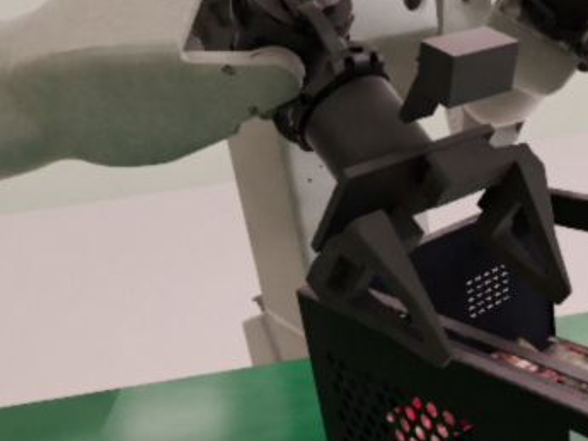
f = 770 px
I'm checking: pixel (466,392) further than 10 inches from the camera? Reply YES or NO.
YES

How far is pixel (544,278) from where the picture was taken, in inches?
16.4

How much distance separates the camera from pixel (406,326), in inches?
14.9

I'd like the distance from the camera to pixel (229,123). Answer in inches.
18.8

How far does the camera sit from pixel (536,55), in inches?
26.1

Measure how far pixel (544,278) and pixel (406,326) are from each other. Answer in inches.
3.7

